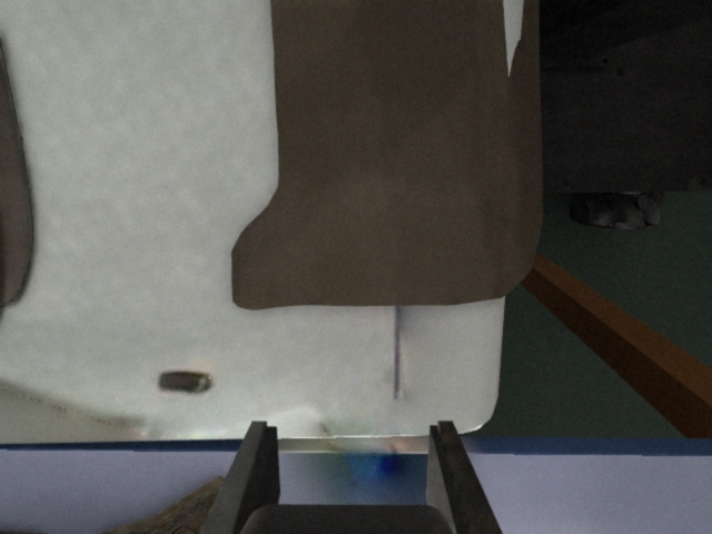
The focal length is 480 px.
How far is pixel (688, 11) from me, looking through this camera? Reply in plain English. Seen from the camera, pixel (688, 11) lies at a depth of 440 millimeters.
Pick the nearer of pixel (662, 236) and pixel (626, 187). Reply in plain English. For pixel (662, 236) versus pixel (626, 187), closer to the camera is pixel (626, 187).
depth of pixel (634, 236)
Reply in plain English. From the lens, pixel (634, 236) is about 1061 millimeters away.
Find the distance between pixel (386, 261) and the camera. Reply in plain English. The range from the camera to pixel (386, 261) is 283 millimeters.
